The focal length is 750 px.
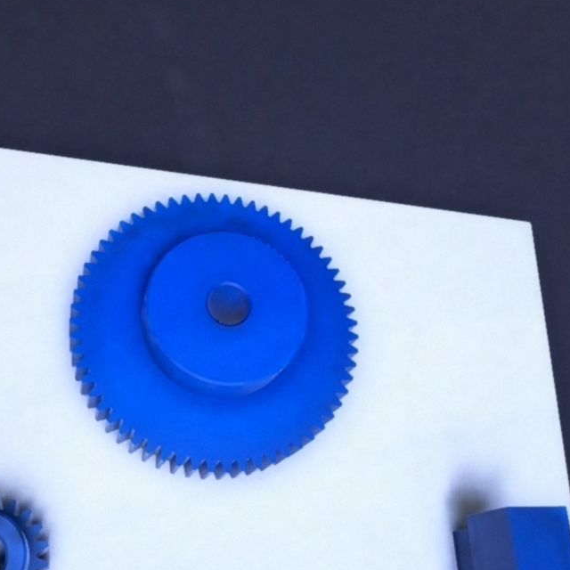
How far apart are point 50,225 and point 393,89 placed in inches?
4.24

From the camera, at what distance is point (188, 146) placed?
19.2 cm

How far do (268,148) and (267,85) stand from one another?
0.81 inches

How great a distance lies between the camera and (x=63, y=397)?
154mm

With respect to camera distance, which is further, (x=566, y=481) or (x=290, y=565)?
(x=566, y=481)

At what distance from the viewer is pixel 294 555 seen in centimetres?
15.4

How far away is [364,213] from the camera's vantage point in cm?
19.0

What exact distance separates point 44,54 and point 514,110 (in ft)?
0.447

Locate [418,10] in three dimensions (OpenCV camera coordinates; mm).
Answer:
(41, -85, 232)

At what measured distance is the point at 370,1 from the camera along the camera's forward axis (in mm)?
228

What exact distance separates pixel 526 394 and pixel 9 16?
0.164m

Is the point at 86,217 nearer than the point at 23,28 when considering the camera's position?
Yes

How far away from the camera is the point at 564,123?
9.01 inches

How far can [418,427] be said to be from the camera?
17.2 centimetres

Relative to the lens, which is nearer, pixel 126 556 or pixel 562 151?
pixel 126 556

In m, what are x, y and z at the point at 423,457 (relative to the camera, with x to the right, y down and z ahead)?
(0.030, 0.038, 0.170)

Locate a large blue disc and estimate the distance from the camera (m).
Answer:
(270,379), 0.151 m

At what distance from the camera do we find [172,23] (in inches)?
8.11
